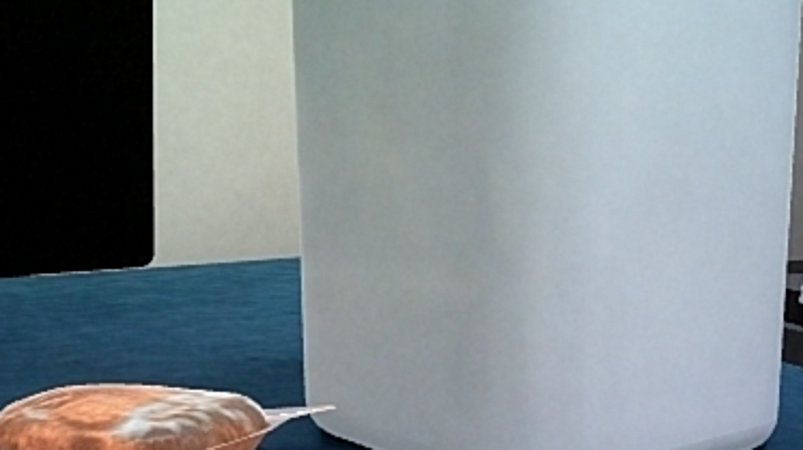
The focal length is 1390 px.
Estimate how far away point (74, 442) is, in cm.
40.9
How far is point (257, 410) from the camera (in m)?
0.441
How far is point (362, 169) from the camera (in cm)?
45.2
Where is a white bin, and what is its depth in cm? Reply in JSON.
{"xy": [590, 242], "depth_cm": 40.2}
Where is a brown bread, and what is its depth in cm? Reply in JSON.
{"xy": [168, 444], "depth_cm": 40.8}
